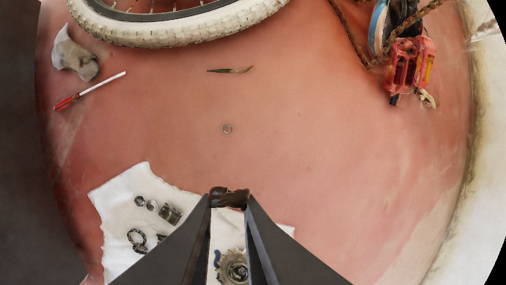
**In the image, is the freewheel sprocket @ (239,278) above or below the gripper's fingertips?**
below

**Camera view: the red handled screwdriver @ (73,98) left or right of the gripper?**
left

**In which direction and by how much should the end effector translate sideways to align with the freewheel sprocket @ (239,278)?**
1.7 cm right

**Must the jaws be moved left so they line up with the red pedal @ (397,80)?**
nope

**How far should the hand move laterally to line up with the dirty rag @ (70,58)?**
21.4 cm left

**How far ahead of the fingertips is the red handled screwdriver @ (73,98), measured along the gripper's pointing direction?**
15.5 cm

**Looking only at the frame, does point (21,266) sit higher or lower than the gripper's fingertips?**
lower

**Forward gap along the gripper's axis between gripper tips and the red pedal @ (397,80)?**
15.8 cm

